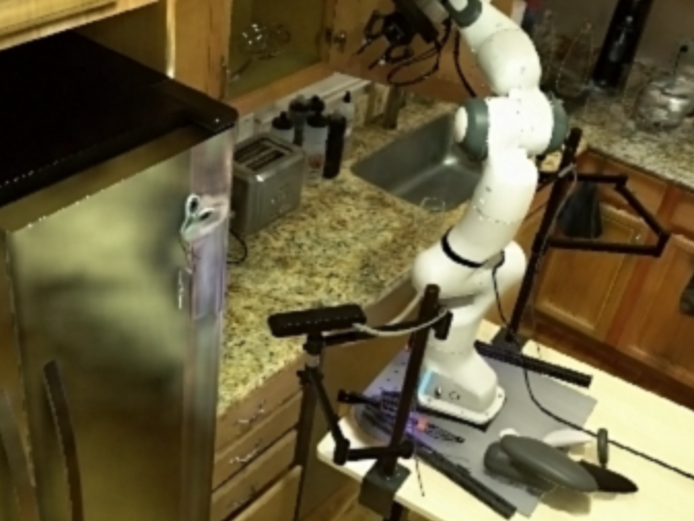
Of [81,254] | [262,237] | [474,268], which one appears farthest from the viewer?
[262,237]

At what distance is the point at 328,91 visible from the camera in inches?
121.24

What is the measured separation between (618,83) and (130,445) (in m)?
2.80

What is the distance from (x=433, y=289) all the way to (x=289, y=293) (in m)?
0.86

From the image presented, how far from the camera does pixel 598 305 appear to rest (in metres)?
3.77

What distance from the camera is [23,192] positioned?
4.062ft

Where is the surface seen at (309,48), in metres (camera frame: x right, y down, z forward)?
(-0.103, -0.566, 2.532)

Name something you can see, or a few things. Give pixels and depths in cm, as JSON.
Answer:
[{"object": "wooden cabinet door", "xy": [643, 336], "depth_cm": 370.4}, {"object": "tall black slab", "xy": [616, 50], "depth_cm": 371.9}, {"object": "steel fridge door", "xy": [97, 237], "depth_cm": 129.3}]

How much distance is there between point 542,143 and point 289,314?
62.7cm

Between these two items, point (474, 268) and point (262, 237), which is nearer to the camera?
point (474, 268)

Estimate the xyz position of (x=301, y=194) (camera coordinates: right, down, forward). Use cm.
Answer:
(-14.5, -20.5, 292.2)

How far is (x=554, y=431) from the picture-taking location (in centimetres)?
213.6

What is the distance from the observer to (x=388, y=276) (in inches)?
103.12

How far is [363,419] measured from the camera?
2.10 metres

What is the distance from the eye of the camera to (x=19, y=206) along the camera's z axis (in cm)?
120.0

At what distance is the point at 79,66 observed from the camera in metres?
1.52

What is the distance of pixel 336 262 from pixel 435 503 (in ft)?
2.93
